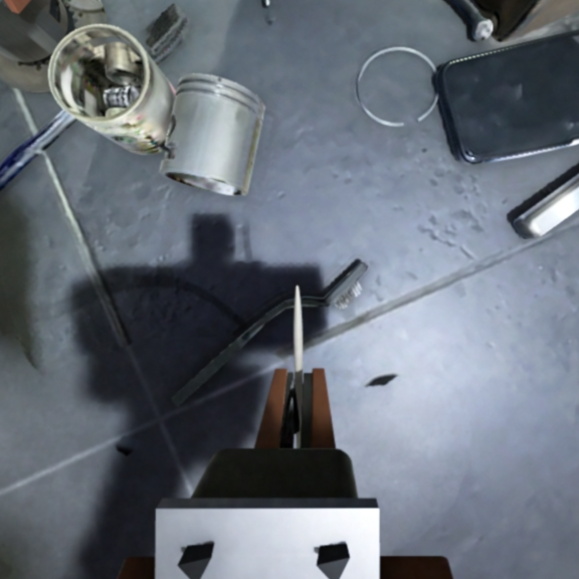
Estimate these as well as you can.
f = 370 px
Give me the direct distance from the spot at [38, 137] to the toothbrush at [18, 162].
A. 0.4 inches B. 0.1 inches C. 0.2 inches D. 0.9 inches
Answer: D
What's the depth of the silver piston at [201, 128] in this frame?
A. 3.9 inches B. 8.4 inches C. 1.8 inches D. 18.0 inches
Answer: B
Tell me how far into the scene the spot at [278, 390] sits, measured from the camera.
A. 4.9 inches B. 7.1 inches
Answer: A
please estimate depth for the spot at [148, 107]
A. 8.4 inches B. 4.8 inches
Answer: A
